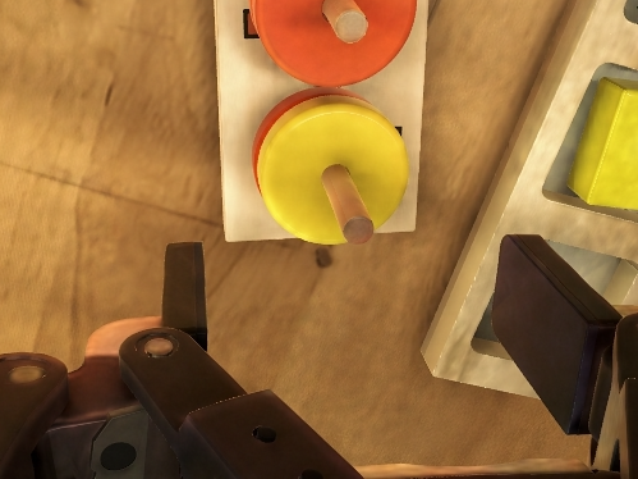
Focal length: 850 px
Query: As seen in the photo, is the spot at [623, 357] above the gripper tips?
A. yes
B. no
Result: B
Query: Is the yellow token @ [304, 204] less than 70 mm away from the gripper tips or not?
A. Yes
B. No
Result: A
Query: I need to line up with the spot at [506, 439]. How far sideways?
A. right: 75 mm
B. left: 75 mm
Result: A
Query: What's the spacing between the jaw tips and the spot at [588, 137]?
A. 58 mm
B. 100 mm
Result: B
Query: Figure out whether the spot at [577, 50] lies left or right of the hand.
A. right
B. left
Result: A
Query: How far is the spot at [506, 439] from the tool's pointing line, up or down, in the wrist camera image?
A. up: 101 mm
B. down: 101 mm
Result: B
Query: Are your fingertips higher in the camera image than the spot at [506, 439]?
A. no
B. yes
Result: B
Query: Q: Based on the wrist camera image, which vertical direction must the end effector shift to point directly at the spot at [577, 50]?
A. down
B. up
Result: B
